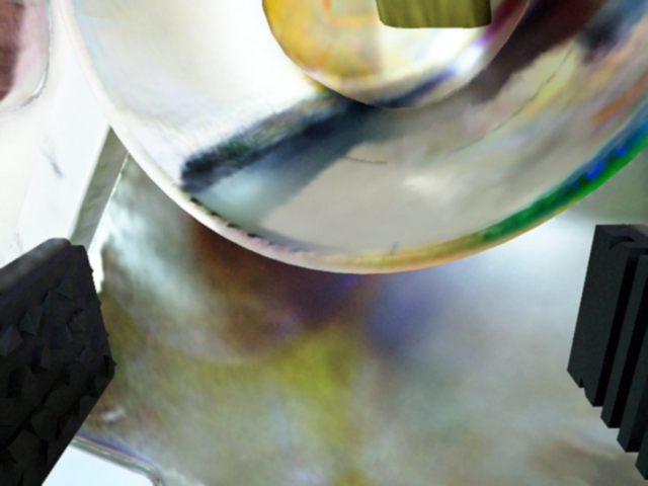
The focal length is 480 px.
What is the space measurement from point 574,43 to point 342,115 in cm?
7.2

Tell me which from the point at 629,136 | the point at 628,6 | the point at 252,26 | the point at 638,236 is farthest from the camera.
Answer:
the point at 252,26

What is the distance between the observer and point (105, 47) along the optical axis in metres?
0.129

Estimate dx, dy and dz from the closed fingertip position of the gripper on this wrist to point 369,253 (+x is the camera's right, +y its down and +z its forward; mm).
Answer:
(8, -7, 44)

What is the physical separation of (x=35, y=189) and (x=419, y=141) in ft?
0.593

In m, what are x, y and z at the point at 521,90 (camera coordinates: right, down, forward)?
(0.057, -0.044, 0.137)

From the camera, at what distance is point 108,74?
0.128 meters

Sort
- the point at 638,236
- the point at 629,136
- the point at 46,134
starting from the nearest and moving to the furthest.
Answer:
the point at 638,236
the point at 629,136
the point at 46,134

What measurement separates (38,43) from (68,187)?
65 millimetres

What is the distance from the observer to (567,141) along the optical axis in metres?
0.110

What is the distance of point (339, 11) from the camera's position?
5.82 inches

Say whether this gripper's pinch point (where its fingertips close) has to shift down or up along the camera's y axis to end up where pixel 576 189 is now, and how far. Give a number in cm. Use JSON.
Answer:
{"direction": "up", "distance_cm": 1.9}

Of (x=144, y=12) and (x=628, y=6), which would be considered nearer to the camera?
(x=628, y=6)

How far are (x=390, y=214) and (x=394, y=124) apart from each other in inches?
1.61

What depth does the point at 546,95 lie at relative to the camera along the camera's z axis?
0.129m

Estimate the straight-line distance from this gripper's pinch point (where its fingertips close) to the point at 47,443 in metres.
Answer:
0.041

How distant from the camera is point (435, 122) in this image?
15.3cm

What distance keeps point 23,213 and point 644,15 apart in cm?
25.3

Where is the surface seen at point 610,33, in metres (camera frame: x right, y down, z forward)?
(0.069, -0.050, 0.115)

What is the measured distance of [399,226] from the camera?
12.6 cm

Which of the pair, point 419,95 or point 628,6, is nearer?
point 628,6

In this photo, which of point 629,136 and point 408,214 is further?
point 408,214

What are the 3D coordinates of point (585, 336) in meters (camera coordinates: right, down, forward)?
(0.037, 0.013, 0.068)

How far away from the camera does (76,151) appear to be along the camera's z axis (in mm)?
208

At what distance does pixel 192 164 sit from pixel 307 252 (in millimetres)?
45

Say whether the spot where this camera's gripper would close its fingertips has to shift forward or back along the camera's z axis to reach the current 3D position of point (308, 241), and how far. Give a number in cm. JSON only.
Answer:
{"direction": "forward", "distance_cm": 5.3}

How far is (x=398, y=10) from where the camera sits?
0.138m
